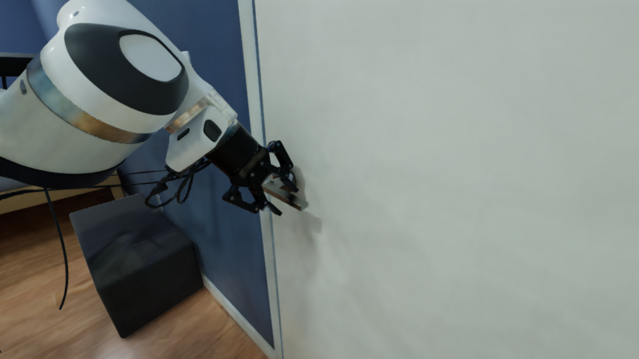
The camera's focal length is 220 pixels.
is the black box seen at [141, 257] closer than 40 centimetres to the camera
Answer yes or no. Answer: No.
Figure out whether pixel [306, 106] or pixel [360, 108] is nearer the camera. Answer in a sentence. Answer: Pixel [360, 108] is in front.
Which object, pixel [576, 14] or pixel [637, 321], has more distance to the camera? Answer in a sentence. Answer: Pixel [637, 321] is deeper.
